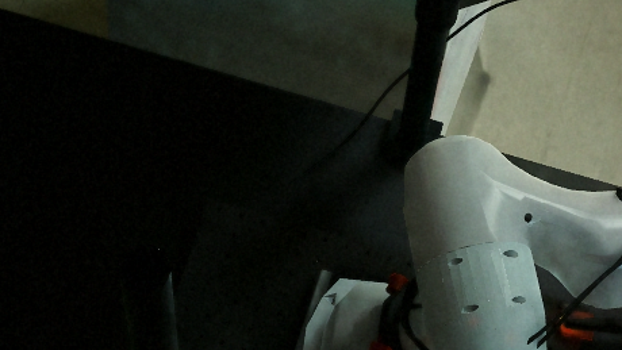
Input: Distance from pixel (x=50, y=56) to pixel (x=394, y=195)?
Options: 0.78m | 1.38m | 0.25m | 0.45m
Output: 0.45m
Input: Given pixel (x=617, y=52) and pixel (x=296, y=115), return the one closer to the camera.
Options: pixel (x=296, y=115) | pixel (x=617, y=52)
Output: pixel (x=296, y=115)
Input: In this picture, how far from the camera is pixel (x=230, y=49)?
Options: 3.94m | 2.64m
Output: 2.64m
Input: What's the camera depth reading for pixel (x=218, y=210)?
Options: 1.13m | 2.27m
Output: 2.27m
